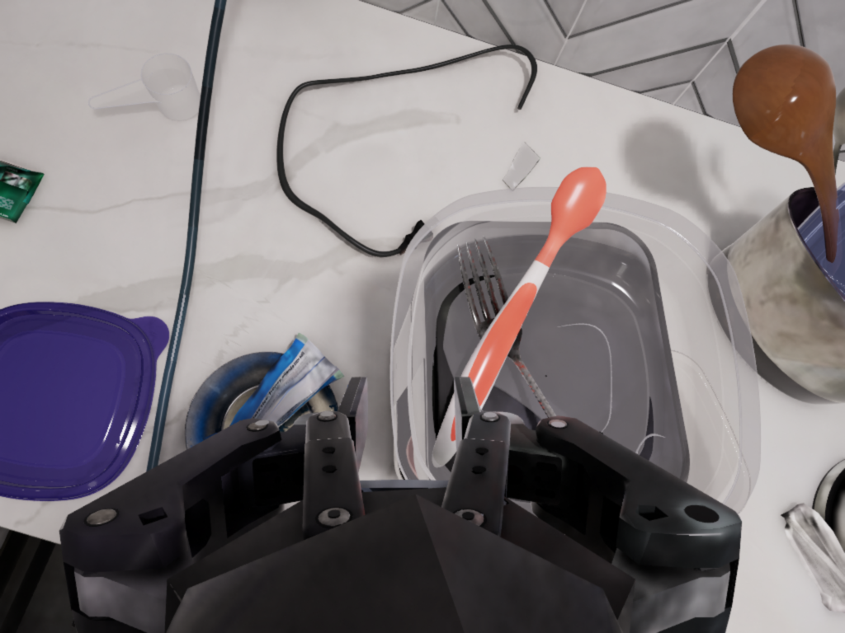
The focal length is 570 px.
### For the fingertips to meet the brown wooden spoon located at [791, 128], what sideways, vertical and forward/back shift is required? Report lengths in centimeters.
27.7 centimeters to the right, 11.8 centimeters up, 24.5 centimeters forward

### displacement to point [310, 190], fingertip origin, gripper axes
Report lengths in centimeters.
11.3 centimeters to the left, 7.1 centimeters up, 41.5 centimeters forward

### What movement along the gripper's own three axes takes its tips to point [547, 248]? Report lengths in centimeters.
6.5 centimeters to the right, 4.7 centimeters up, 8.3 centimeters forward

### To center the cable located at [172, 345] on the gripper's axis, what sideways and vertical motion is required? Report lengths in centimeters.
21.1 centimeters to the left, 5.8 centimeters down

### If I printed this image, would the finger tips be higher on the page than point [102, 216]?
no

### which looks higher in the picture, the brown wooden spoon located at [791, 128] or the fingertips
the brown wooden spoon located at [791, 128]

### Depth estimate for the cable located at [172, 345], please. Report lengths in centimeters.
49.1 centimeters

